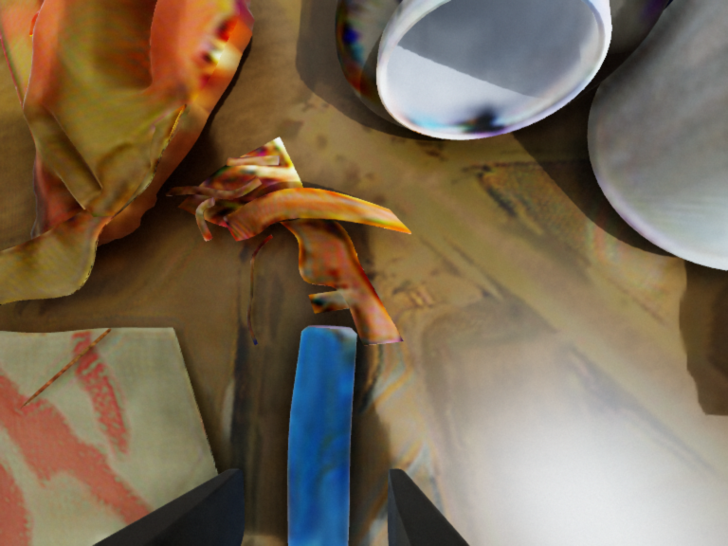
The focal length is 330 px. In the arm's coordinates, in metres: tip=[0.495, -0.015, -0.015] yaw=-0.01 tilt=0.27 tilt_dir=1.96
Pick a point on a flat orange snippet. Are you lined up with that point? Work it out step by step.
Flat orange snippet: at (327, 247)
Where the gripper would land: (326, 475)
Offset right in the image ≈ 0.000 m
Offset up in the image ≈ 0.054 m
Image right, in the arm's axes = (cos(yaw), sin(yaw)) = (cos(-0.01), sin(-0.01)) = (1.000, -0.010)
Image up, in the arm's axes = (-sin(yaw), cos(yaw)) = (0.010, 1.000)
Move = offset right · image right + offset up · image up = 0.000 · (1.000, -0.010) + 0.054 · (0.010, 1.000) = (0.001, 0.054) m
Target = tip + move = (0.495, -0.015) + (0.001, 0.054) = (0.496, 0.039) m
Distance to move = √(0.001² + 0.054²) = 0.054 m
Lined up (within 0.02 m)? 0.054 ≥ 0.02, so no
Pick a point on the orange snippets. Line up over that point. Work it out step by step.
Orange snippets: at (265, 188)
Where the gripper would land: (326, 475)
Offset right in the image ≈ -0.017 m
Offset up in the image ≈ 0.071 m
Image right, in the arm's axes = (cos(yaw), sin(yaw)) = (cos(-0.01), sin(-0.01)) = (1.000, -0.010)
Image up, in the arm's axes = (-sin(yaw), cos(yaw)) = (0.010, 1.000)
Move = offset right · image right + offset up · image up = -0.017 · (1.000, -0.010) + 0.071 · (0.010, 1.000) = (-0.016, 0.071) m
Target = tip + move = (0.495, -0.015) + (-0.016, 0.071) = (0.479, 0.056) m
Distance to move = √((-0.016)² + 0.071²) = 0.073 m
Lined up before the move (within 0.02 m)? 0.073 ≥ 0.02, so no
